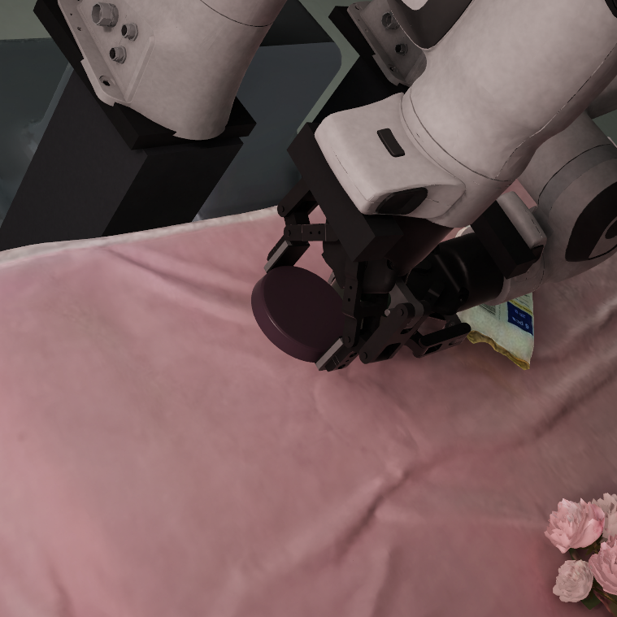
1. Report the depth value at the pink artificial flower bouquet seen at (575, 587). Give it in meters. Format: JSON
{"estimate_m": 0.82}
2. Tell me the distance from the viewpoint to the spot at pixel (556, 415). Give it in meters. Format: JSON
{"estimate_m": 1.02}
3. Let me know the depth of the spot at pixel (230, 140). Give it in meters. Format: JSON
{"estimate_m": 1.01}
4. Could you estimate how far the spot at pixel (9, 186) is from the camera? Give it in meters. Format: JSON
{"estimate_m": 1.29}
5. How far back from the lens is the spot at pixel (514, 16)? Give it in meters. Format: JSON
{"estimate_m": 0.48}
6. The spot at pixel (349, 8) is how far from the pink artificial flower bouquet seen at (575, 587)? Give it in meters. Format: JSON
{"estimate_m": 0.88}
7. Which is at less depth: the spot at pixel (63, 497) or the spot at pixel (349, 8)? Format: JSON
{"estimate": "spot at pixel (63, 497)"}
